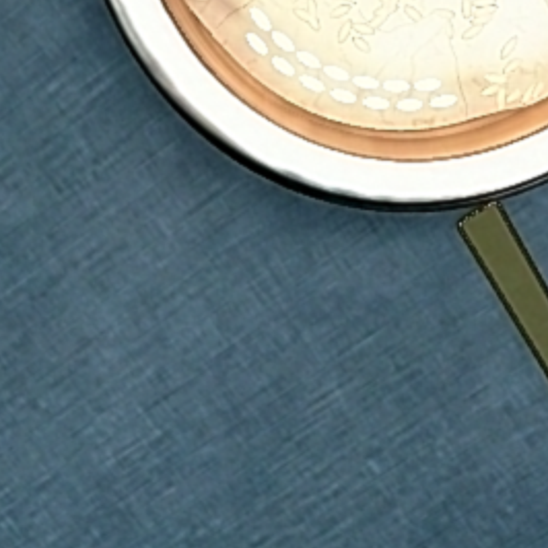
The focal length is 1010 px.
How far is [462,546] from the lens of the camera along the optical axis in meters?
0.276

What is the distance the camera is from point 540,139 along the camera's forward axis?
0.216 metres

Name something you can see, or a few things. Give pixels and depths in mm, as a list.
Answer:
- metal bowl (192, 64): 208 mm

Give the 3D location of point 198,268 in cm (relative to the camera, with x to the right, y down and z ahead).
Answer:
(-1.9, -0.1, 25.6)

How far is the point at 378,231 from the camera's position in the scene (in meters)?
0.256

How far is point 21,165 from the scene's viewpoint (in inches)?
9.75

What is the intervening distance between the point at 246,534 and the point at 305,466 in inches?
1.01

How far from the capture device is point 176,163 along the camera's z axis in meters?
0.250

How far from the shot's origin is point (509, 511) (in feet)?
0.900

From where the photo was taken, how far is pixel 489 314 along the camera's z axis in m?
0.262

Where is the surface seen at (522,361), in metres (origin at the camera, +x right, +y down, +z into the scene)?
(0.065, 0.023, 0.265)

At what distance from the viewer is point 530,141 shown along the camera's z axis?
0.707ft
